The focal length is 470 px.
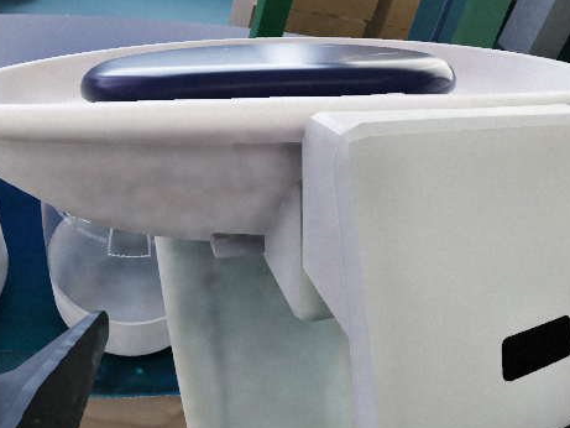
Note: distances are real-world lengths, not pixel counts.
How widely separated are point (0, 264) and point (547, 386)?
50.9cm

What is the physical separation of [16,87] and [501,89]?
11.7cm

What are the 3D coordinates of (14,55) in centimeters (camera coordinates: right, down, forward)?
(-52.1, -29.9, 77.0)

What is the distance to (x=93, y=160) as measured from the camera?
3.7 centimetres

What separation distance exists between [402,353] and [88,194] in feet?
0.107

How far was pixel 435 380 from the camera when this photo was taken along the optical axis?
27mm

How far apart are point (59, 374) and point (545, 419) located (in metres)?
0.075

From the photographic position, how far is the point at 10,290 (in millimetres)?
469

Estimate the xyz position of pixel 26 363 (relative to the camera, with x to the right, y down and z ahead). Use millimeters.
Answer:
(-46, 27, 73)

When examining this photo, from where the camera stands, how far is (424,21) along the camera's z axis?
260mm

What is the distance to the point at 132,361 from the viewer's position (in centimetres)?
45.5

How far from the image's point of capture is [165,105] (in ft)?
0.107

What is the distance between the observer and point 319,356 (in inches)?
4.79

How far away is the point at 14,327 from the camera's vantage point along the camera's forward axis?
1.446 feet

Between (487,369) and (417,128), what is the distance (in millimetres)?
17

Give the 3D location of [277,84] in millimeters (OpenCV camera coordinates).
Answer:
(-1, -17, 59)

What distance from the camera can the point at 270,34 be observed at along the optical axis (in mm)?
642

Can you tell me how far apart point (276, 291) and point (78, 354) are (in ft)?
0.155
